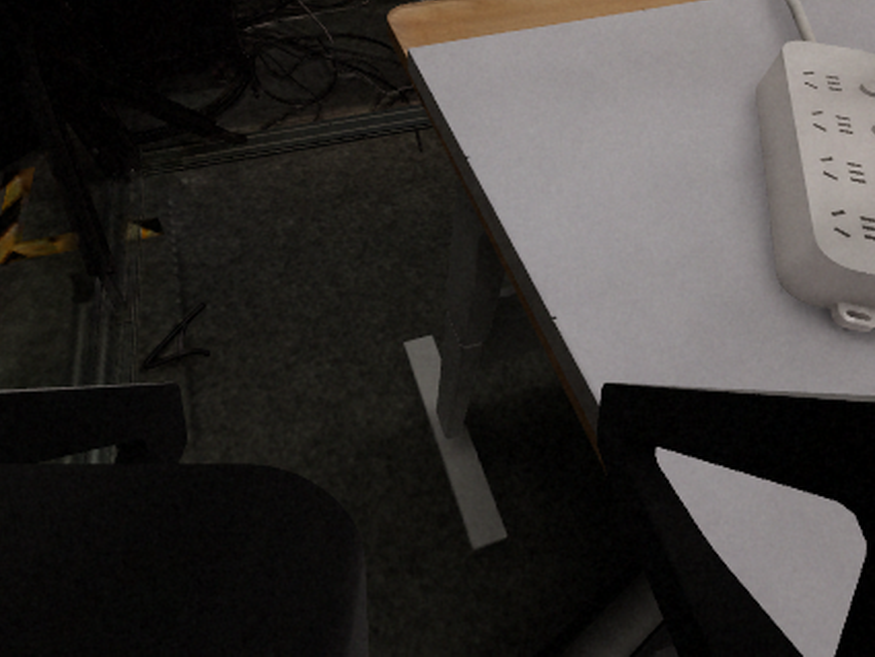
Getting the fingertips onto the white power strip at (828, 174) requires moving 0.227 meters to the right, 0.051 meters up and 0.185 meters forward.
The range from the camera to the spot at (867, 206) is 0.256 meters.
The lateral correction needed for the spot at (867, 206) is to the right.
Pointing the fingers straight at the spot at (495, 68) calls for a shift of 0.059 meters to the right and 0.126 meters up.
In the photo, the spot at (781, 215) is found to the right of the gripper.
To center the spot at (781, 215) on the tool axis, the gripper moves 0.209 meters to the right and 0.029 meters up.
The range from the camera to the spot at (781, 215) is 0.280 meters.
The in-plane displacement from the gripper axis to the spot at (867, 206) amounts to 0.237 meters to the right and 0.035 meters up.
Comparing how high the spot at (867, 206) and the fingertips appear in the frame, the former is higher.
